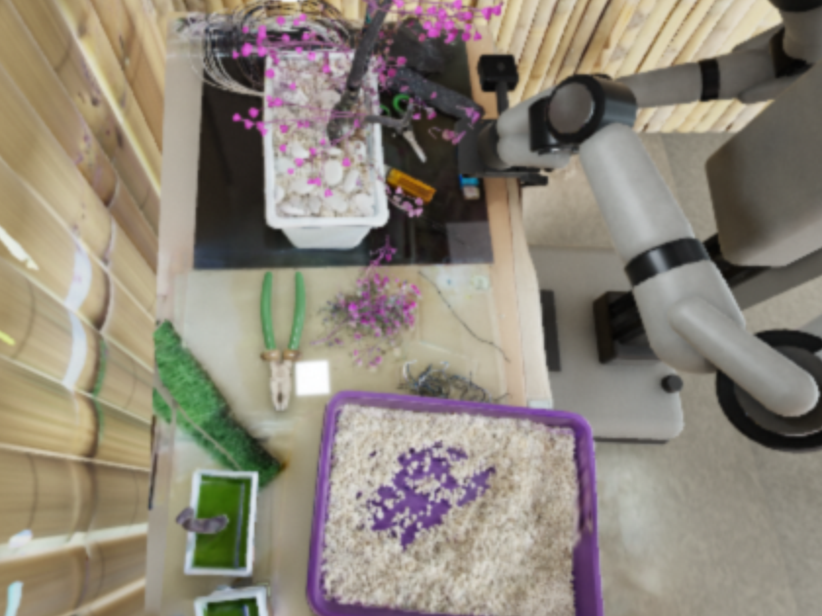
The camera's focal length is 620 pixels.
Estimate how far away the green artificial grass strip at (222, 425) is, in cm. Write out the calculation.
Physical span ~ 23.6 cm
Edges: (152, 334), (266, 482)
Apparent span = sqrt((266 - 152)**2 + (482 - 334)**2) = 187 px
Distance = focal length * physical span / apparent span = 620 * 23.6 / 187 = 78.2 cm
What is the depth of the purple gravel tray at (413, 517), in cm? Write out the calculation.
Physical span ~ 32.1 cm
Edges: (313, 503), (598, 531)
Apparent span = sqrt((598 - 313)**2 + (531 - 503)**2) = 286 px
Distance = focal length * physical span / apparent span = 620 * 32.1 / 286 = 69.6 cm
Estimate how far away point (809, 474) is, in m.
1.572
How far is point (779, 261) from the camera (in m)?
0.814
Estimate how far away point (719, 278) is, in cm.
50.0
